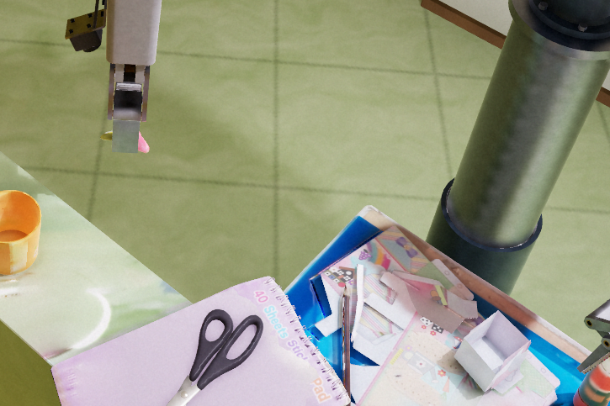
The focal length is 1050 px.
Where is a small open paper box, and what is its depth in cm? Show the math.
Pixel: (498, 356)
Endpoints: (467, 372), (517, 329)
Apparent size = √((517 - 467)² + (372 - 329)²) = 66 px
Actual size ≈ 7.0 cm
Depth = focal length · actual size / apparent size = 1050 · 7.0 / 66 = 111.4 cm
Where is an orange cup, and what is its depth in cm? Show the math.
Pixel: (3, 215)
Endpoints: (7, 190), (7, 274)
Apparent size = 274 - 190 = 84 px
Actual size ≈ 7.4 cm
Depth = focal length · actual size / apparent size = 1050 · 7.4 / 84 = 92.5 cm
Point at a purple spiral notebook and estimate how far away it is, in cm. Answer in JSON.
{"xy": [123, 392], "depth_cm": 84.8}
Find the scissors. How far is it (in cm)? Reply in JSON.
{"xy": [221, 365], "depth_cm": 86.3}
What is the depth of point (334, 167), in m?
2.693
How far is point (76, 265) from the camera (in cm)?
94.0
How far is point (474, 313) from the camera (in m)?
1.174
